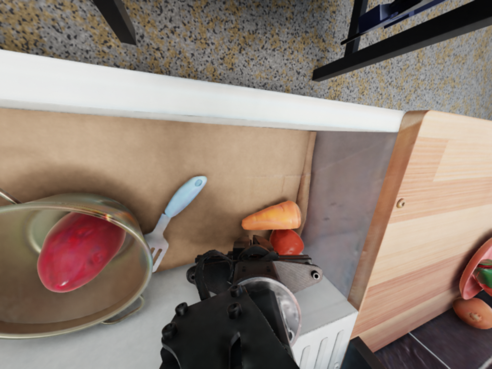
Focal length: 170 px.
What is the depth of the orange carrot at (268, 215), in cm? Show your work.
True size ~ 5.6 cm
Opposite edges: (248, 216), (301, 214)
Apparent size = sqrt((301 - 248)**2 + (216 - 214)**2) = 53 px
Depth = focal length * true size / apparent size = 170 * 5.6 / 53 = 18.0 cm
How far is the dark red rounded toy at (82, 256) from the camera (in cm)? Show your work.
True size ~ 4.1 cm
Opposite edges: (51, 228), (100, 272)
Apparent size = sqrt((100 - 51)**2 + (272 - 228)**2) = 66 px
Depth = focal length * true size / apparent size = 170 * 4.1 / 66 = 10.6 cm
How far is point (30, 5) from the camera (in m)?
0.366
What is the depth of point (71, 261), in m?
0.094
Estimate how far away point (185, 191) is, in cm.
14.2
